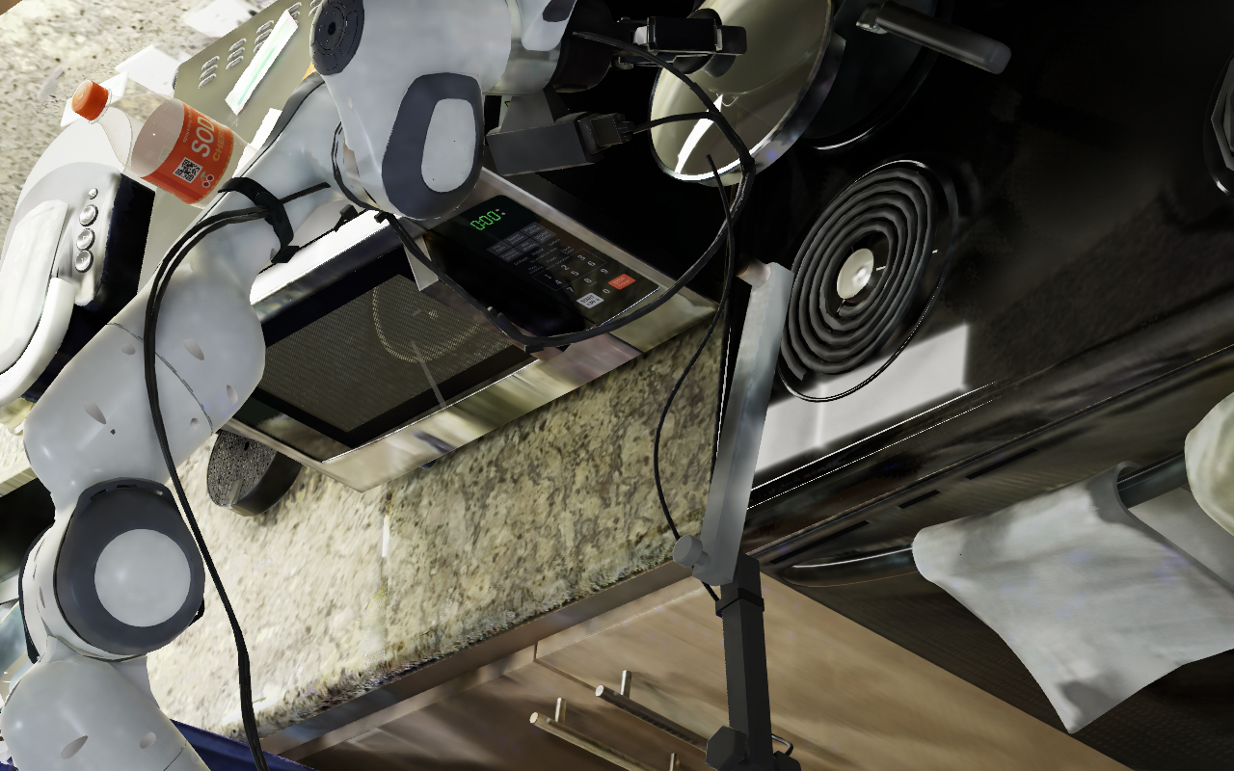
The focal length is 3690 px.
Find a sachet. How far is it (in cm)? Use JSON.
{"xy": [273, 46], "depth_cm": 324.5}
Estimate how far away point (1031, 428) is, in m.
2.660
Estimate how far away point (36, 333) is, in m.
3.337
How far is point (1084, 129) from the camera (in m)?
2.717
